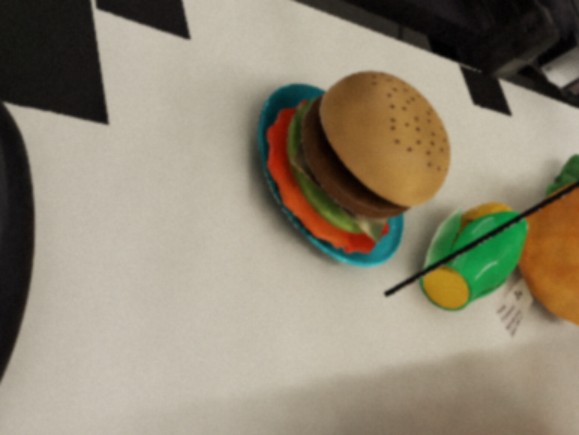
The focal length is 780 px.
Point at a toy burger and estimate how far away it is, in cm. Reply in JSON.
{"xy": [402, 162], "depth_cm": 32.6}
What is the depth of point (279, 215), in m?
0.361
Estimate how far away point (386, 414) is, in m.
0.354
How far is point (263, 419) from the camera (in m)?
0.307
